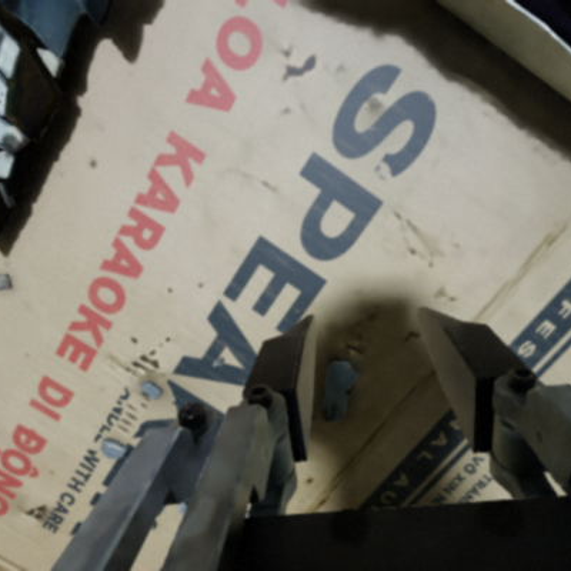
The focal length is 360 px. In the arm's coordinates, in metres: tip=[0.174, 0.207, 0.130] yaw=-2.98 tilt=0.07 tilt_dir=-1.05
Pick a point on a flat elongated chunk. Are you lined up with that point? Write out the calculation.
Flat elongated chunk: pixel (334, 394)
Going straight down, the gripper lands at: (359, 275)
Offset right in the picture ~ -0.021 m
Offset up in the picture ~ -0.073 m
Picture right, in the arm's axes = (cos(yaw), sin(yaw)) = (cos(-2.98), sin(-2.98)) = (-0.987, -0.161)
Picture up, in the arm's axes = (-sin(yaw), cos(yaw)) = (0.161, -0.987)
Move = offset right * picture right + offset up * picture up = -0.021 * (-0.987, -0.161) + (-0.073) * (0.161, -0.987) = (0.009, 0.075) m
Goal = tip + move = (0.174, 0.207) + (0.009, 0.075) = (0.183, 0.282) m
Length of the move = sqrt(0.009**2 + 0.075**2) = 0.076 m
Lined up (within 0.02 m)? 0.076 >= 0.02, so no
